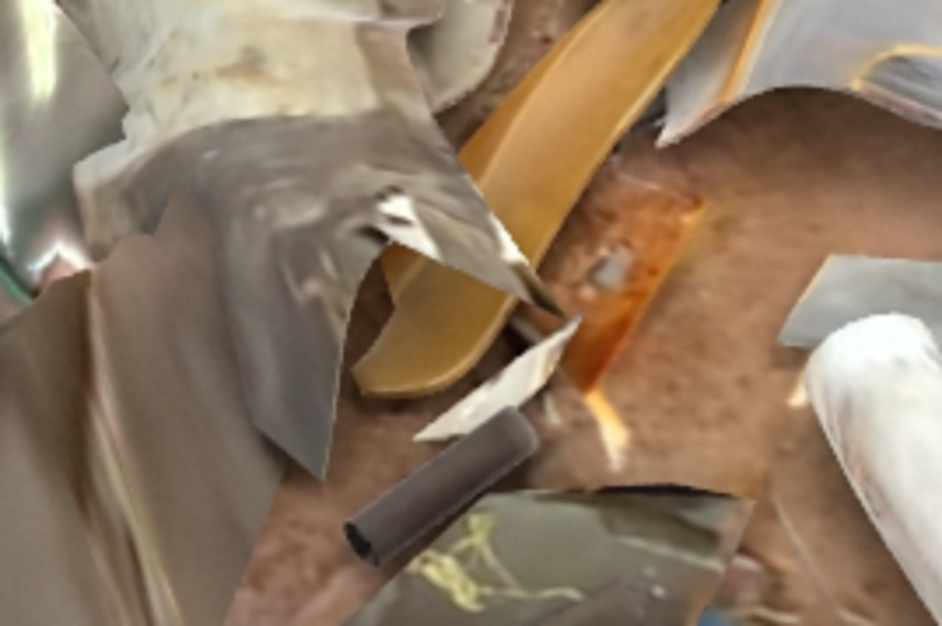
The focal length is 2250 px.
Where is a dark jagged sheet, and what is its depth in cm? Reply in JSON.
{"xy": [590, 596], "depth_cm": 65.3}
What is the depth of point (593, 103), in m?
0.776
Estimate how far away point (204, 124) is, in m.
0.741
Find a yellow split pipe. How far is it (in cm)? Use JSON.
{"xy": [649, 40], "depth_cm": 78.6}
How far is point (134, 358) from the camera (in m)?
0.681
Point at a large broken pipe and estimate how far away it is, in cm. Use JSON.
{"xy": [288, 117], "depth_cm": 73.9}
